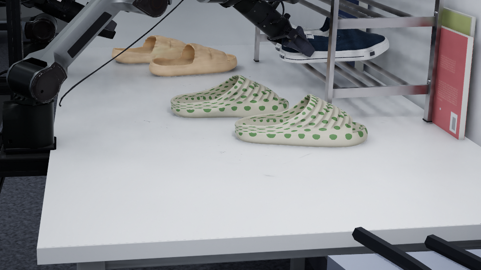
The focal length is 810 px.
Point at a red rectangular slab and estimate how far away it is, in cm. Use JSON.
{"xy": [459, 78], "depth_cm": 154.6}
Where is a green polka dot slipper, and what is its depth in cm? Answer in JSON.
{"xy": [323, 118], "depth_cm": 150.8}
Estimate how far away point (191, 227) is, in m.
1.144
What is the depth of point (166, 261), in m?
1.170
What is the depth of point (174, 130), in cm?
160.5
